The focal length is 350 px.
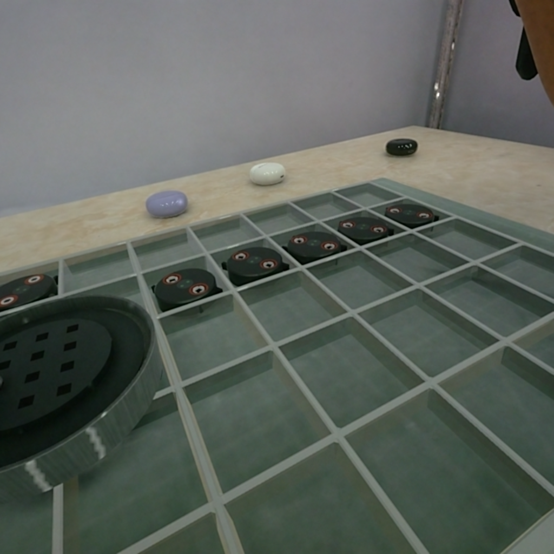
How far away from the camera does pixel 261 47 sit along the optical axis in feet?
1.77

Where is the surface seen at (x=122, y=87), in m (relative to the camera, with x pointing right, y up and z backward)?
(-0.212, 0.260, -0.479)

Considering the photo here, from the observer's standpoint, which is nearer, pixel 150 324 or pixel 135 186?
pixel 150 324

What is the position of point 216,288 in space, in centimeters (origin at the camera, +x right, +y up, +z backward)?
(-4.5, -0.9, -25.6)

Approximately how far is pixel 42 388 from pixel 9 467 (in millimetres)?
39

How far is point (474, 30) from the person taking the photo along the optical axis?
64.6 cm

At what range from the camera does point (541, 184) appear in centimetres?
41.8

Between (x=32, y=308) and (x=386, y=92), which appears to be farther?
(x=386, y=92)

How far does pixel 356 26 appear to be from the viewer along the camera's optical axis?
1.953ft

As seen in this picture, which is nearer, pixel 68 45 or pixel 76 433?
pixel 76 433

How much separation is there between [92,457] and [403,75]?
785 millimetres

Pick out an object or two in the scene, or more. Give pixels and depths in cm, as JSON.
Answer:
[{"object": "round black dish", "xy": [68, 465], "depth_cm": 13.7}, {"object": "black charging case", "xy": [407, 146], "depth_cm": 53.8}, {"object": "white charging case", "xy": [272, 169], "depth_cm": 47.6}]

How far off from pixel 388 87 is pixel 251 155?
312mm

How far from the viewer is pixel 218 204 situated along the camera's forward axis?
440mm

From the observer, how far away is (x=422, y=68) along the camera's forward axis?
2.289ft

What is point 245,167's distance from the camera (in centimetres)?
56.7

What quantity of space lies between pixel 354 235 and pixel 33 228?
37.7cm

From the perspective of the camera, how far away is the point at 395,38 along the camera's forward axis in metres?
0.64
